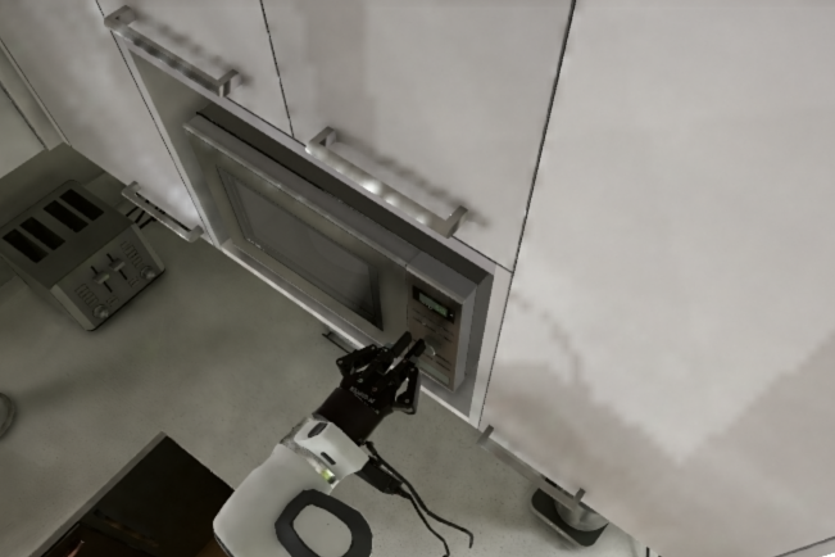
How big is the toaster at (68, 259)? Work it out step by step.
Actual size ~ 29.5 cm
Edge pixels: (34, 289), (124, 214)
Apparent size = sqrt((124 - 34)**2 + (289 - 214)**2) = 117 px
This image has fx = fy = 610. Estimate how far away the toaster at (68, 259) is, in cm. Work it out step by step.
Depth = focal length * actual size / apparent size = 610 * 29.5 / 117 = 153.8 cm
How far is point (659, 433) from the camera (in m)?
0.645
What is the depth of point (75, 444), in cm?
142.6
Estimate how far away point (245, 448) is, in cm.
144.6
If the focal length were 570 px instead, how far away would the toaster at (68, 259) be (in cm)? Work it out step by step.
Depth = focal length * actual size / apparent size = 570 * 29.5 / 117 = 143.7 cm
